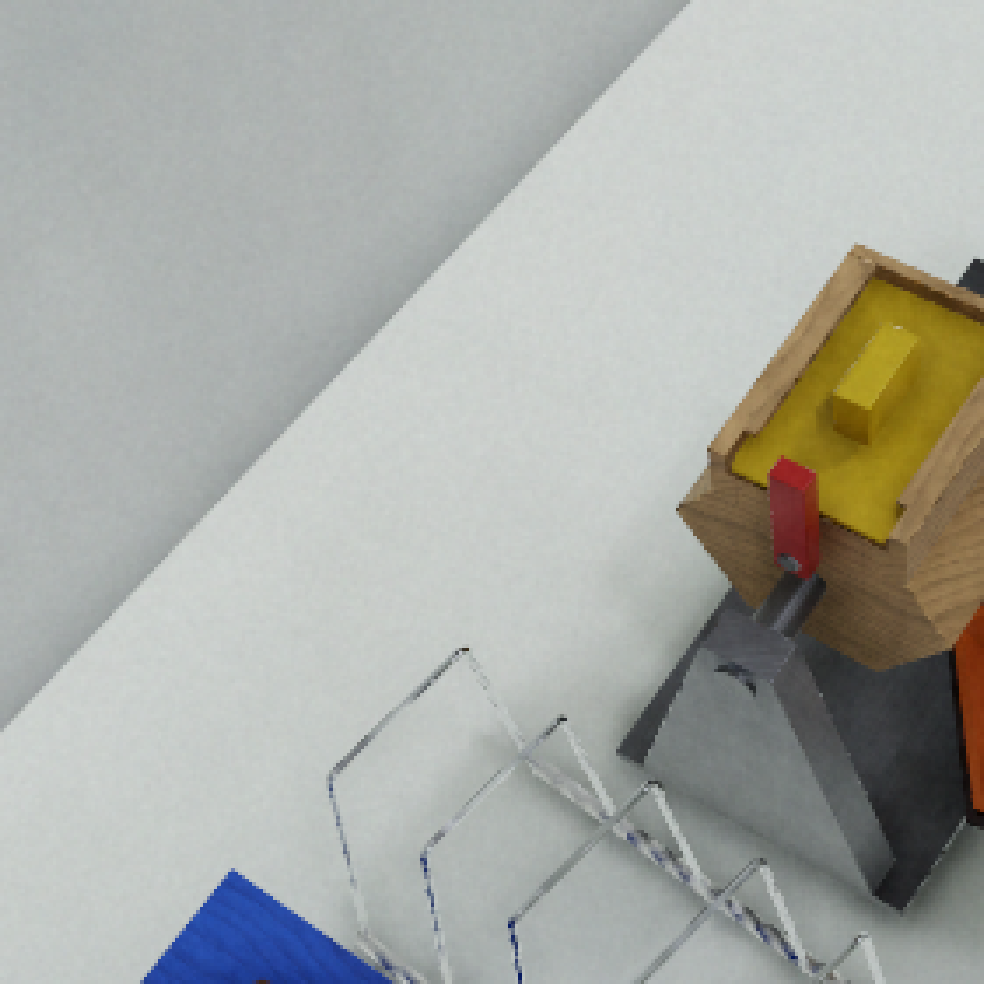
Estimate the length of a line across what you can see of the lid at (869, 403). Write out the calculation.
Real size ≈ 4.1 cm
Edge pixels: (808, 367), (938, 444)
Apparent size = √((938 − 808)² + (444 − 367)²) = 151 px
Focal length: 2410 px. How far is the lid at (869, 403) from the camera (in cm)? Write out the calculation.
Depth = focal length × real size / apparent size = 2410 × 4.1 / 151 = 65.4 cm
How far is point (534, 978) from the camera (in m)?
0.77
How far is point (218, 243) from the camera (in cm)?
79.2
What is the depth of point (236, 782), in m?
0.82
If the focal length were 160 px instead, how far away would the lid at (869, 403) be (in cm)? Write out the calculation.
Depth = focal length × real size / apparent size = 160 × 4.1 / 151 = 4.3 cm
